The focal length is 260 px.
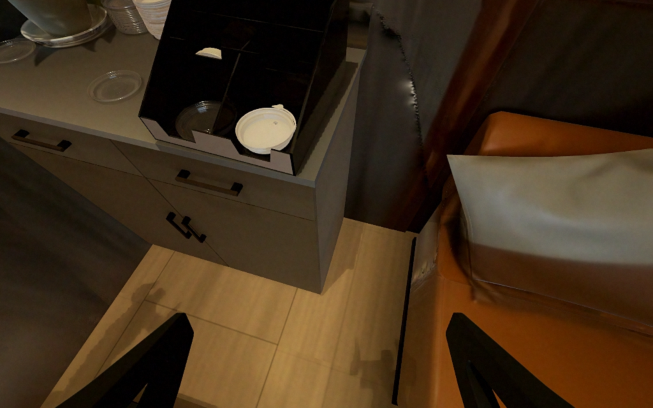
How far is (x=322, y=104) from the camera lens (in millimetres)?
433

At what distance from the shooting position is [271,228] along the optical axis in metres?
0.630

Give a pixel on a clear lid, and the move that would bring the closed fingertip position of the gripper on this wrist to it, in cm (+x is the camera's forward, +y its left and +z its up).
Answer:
(119, 80), offset (42.2, 40.7, 29.1)

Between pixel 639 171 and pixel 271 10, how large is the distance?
0.656 metres

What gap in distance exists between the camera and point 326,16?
1.488 feet

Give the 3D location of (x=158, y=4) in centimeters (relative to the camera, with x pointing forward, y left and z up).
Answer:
(54.2, 34.5, 41.0)

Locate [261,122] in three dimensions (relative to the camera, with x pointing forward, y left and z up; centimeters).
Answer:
(44.9, 11.1, 13.9)

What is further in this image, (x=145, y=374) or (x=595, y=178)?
(x=595, y=178)

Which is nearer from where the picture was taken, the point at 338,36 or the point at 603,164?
the point at 338,36

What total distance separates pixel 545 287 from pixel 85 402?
2.541 ft

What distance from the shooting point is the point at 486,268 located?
2.101 feet

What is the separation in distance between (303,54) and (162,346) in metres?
0.447

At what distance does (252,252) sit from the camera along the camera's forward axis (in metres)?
0.835

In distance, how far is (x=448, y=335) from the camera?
0.102 m

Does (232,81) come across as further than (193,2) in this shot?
No

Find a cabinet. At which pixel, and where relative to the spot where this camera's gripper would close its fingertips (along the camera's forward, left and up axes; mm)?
(268, 249), offset (667, 165, -87)

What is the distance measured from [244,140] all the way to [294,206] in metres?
0.153

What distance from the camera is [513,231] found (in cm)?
55.9

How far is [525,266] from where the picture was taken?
58.3 cm
